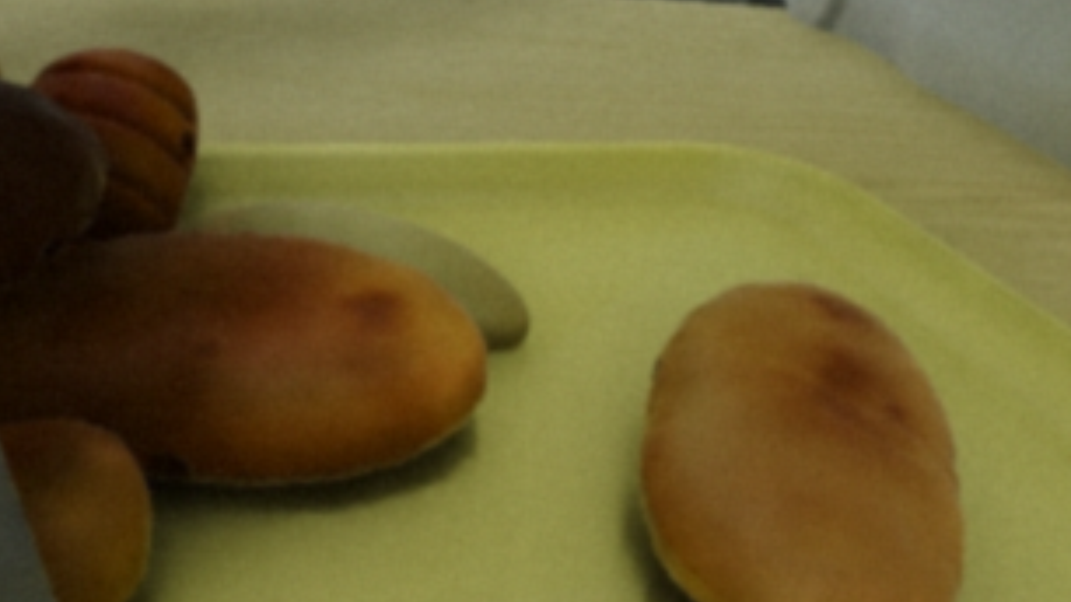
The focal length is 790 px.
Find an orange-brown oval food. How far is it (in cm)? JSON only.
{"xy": [796, 572], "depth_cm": 7.6}
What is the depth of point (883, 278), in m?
0.16
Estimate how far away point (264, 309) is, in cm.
9.6
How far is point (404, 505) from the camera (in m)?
0.10
